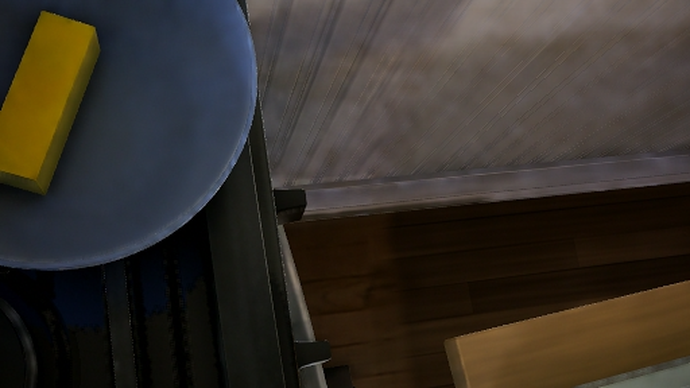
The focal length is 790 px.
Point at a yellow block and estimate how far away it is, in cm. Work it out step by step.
Position in the image: (37, 94)
Opposite edges: (10, 185), (73, 20)
Size in pixels = sqrt((73 - 10)**2 + (185 - 20)**2) = 177 px
Real size ~ 8.4 cm
Distance from the camera = focal length * real size / size in pixels = 790 * 8.4 / 177 = 37.5 cm
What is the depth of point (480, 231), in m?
1.444
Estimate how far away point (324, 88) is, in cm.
84.9
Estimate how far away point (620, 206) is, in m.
1.513
